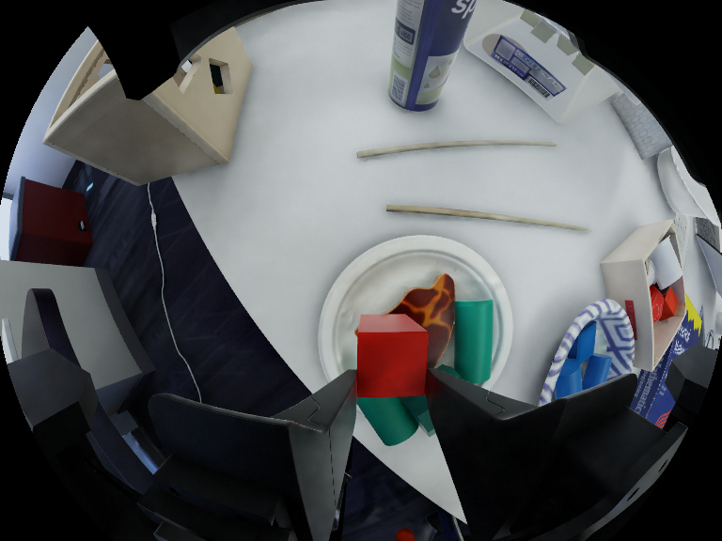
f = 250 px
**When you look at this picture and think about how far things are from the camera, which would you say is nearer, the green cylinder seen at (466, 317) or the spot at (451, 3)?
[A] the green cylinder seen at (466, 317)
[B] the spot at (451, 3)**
B

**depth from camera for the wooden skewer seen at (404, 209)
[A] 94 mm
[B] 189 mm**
B

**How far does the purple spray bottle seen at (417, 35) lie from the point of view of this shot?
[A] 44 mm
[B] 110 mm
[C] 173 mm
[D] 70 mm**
B

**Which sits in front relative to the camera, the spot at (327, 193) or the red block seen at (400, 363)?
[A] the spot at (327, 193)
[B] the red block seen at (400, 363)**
B

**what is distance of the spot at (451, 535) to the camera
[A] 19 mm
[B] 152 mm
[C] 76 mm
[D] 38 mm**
B

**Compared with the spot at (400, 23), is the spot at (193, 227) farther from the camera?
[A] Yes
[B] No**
A

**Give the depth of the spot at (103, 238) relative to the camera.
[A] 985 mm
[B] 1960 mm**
A

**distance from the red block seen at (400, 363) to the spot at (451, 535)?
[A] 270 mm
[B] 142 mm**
A

